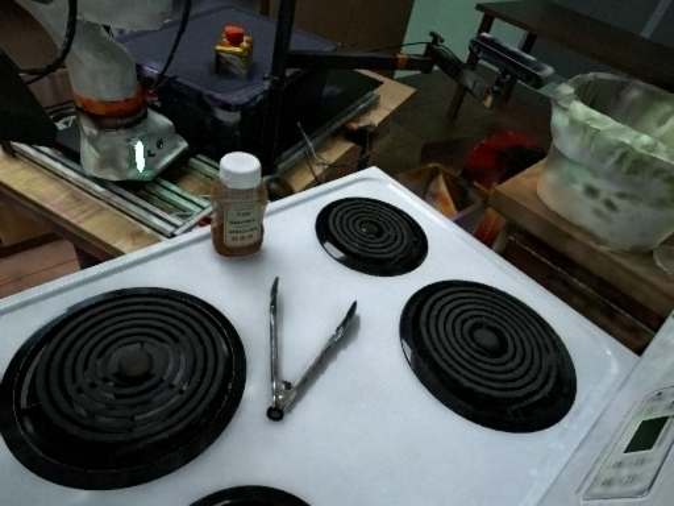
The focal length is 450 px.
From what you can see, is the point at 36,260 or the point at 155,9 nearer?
the point at 155,9

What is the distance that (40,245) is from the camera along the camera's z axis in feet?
5.656

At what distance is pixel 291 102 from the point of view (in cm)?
115.1

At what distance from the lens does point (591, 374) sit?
24.46 inches

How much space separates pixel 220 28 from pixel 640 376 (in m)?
1.192

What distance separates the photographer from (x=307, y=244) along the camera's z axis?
2.341 ft

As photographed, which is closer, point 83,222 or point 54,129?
point 54,129

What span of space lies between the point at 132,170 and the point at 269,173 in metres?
0.287

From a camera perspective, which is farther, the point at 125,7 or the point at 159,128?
the point at 159,128

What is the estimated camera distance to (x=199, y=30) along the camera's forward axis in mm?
1151

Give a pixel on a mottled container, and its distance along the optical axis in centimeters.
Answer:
(618, 181), 77.6 centimeters

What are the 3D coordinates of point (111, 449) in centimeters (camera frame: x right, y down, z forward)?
(-23.0, 20.1, 46.2)

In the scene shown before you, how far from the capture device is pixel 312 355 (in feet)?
1.858

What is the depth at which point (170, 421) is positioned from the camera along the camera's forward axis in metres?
0.460

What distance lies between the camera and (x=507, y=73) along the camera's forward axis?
0.817 metres

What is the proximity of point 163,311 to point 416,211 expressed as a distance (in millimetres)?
473

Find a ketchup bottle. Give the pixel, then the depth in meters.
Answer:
(231, 233), 0.631 meters

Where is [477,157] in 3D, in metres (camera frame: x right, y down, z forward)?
(0.398, -0.271, 1.286)

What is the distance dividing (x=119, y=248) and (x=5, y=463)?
19.55 inches
